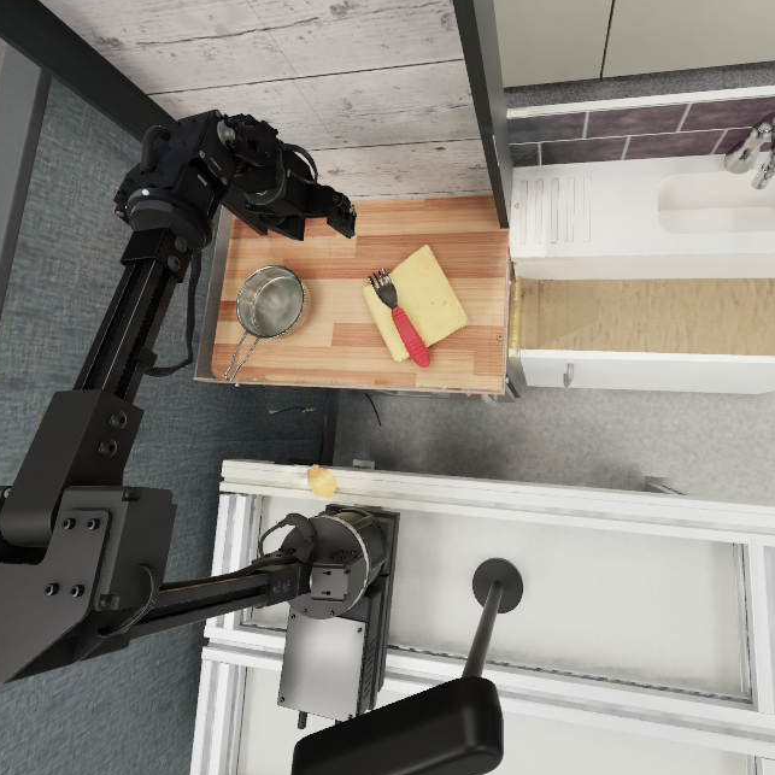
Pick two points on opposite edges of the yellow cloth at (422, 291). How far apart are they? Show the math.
True span ≈ 11.5 cm
Edges: (405, 260), (446, 336)
Span in the image = sqrt((446 - 405)^2 + (336 - 260)^2) = 86 px
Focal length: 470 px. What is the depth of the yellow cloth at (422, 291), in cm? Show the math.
Depth = focal length * true span / span in the image = 470 * 11.5 / 86 = 62.8 cm
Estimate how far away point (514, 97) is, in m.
1.237
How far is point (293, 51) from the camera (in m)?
0.390
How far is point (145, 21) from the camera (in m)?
0.371
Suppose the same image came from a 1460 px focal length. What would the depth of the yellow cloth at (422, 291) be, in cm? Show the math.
Depth = focal length * true span / span in the image = 1460 * 11.5 / 86 = 195.2 cm
